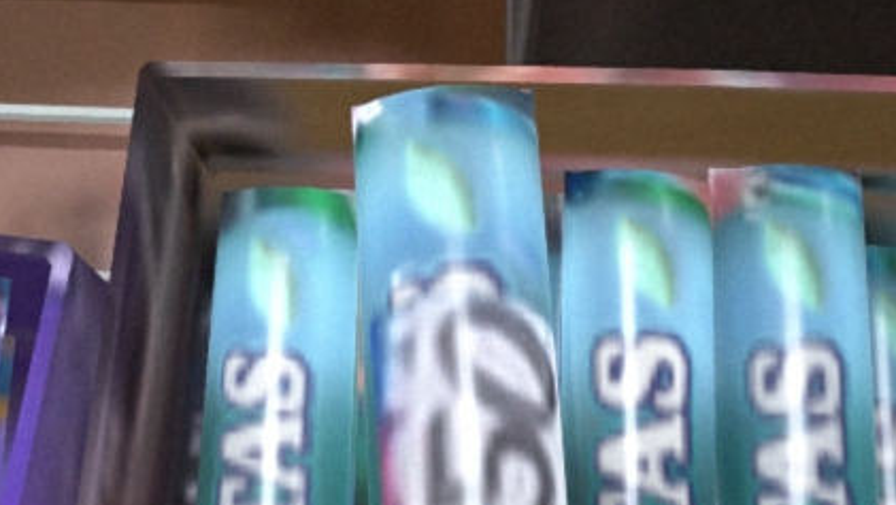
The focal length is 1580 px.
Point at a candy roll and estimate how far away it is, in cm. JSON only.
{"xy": [462, 288], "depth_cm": 15.8}
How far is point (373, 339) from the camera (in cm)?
16.2
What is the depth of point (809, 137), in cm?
19.1
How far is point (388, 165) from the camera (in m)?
0.167
